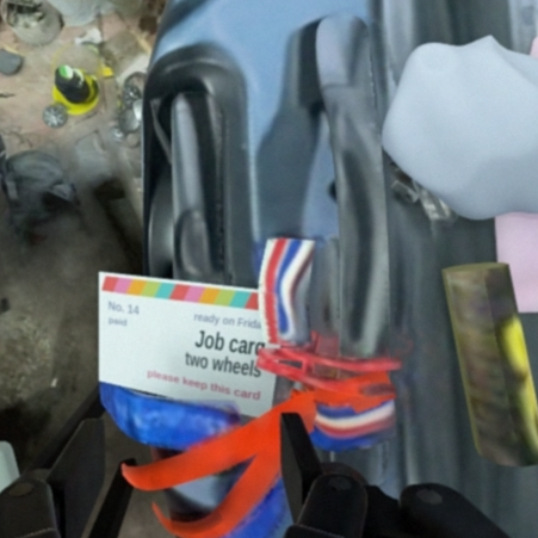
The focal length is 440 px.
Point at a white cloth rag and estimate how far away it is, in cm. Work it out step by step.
Location: (495, 143)
Edge pixels: (467, 44), (488, 218)
Size in pixels = sqrt((488 - 467)**2 + (218 - 44)**2) = 175 px
Actual size ~ 7.5 cm
Distance from the camera = focal length * actual size / size in pixels = 440 * 7.5 / 175 = 18.9 cm
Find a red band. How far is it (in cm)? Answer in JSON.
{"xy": [311, 381], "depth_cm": 17.8}
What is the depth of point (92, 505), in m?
0.132
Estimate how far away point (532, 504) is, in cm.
20.6
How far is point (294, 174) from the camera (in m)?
0.208
